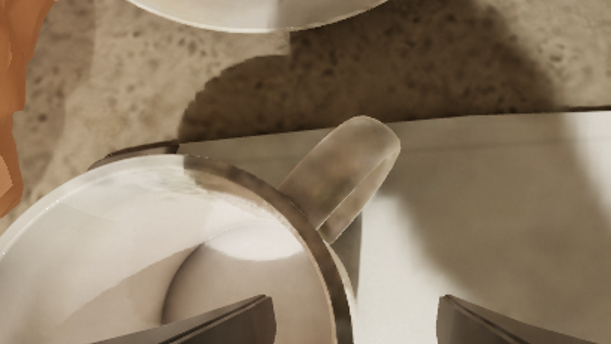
Operator: Range to the spot at pixel column 6, row 277?
A. 2.0 in B. 4.3 in C. 1.0 in
Robot: B.
Operator: Does the hand's line of travel pass the spot at pixel column 6, row 277 at a distance of 2 in or less?
A. No B. Yes
Robot: A.
